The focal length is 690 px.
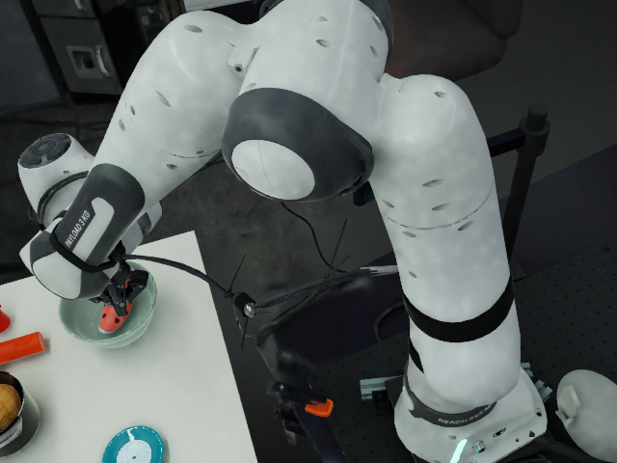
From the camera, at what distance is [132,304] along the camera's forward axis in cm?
125.6

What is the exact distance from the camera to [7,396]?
1.09 metres

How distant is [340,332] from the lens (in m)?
1.20

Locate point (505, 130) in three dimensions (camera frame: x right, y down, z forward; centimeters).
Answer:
(74.1, -37.8, 259.7)

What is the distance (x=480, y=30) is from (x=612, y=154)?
75.1 cm

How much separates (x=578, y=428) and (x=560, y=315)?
0.25 metres

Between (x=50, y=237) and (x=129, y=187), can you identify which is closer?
(x=129, y=187)

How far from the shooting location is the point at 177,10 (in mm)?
2634

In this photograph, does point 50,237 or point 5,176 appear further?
point 5,176

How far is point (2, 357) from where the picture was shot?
3.909ft

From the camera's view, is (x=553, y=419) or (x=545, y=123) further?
(x=553, y=419)

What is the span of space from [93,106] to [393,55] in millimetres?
1440

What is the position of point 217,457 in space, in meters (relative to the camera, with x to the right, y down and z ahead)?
(-0.142, 0.353, 1.079)

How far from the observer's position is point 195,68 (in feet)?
1.86

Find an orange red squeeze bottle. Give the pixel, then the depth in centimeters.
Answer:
(12, 349), 119.3 centimeters

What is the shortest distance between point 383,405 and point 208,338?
1.094ft

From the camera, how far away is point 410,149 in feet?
1.82

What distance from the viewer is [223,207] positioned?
2.45 meters
